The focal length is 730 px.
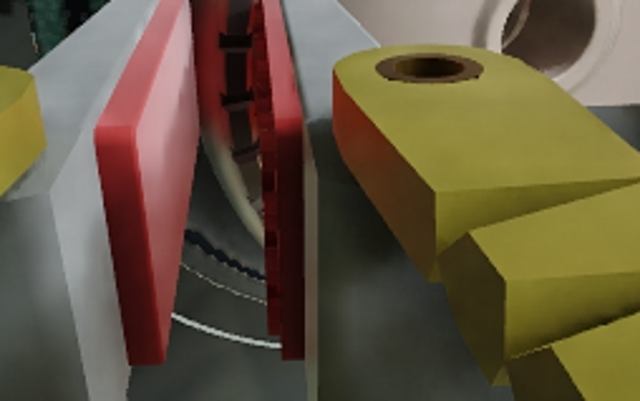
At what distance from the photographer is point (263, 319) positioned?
182 mm

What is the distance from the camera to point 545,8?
0.14 meters

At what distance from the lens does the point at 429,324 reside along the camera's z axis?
1.74 inches

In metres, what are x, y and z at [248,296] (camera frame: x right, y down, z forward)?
(-0.018, 0.023, 0.175)

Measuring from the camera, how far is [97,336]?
4.9 centimetres

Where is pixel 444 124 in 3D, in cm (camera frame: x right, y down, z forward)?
(0.6, -0.3, 3.5)

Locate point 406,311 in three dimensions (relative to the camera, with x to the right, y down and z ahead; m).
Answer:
(0.005, 0.007, 0.044)

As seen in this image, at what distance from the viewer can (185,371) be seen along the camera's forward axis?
0.18m

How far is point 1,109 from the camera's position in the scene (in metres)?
0.04

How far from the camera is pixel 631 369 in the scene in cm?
1.9

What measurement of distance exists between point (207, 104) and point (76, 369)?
0.07 m

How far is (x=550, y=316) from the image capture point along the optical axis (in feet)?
0.08

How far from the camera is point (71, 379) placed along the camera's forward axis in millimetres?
45

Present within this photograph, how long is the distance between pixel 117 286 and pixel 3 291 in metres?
0.02

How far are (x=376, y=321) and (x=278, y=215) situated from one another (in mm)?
14
